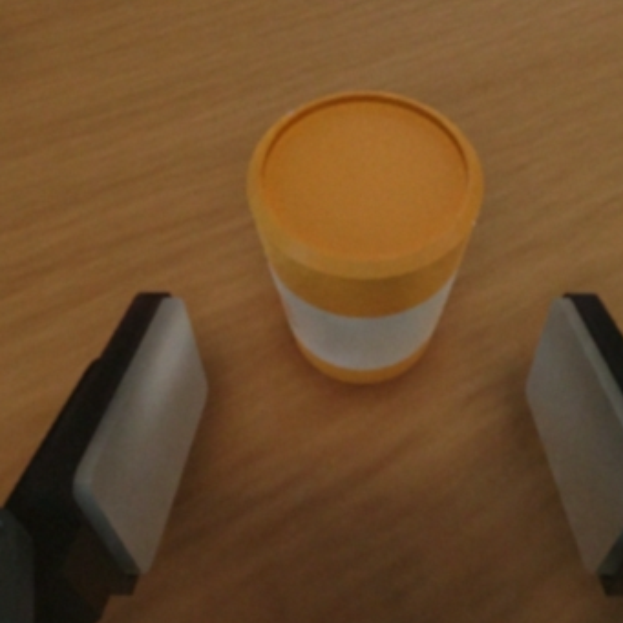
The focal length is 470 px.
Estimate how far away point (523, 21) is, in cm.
21.5
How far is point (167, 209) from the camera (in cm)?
16.0
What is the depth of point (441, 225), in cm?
7.8
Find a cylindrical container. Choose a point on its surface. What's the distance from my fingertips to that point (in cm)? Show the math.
Where the fingertips would meet: at (366, 321), depth ≈ 10.5 cm
Cylindrical container: at (357, 243), depth ≈ 7.6 cm
Forward = object depth − fingertip depth = 7.6 − 10.5 = -2.9 cm
Right of the fingertips ≈ -0.2 cm
Down from the fingertips ≈ -1.7 cm
Straight-line distance = √(forward² + right² + down²) = √((-2.9)² + (-0.2)² + (-1.7)²) = 3.4 cm
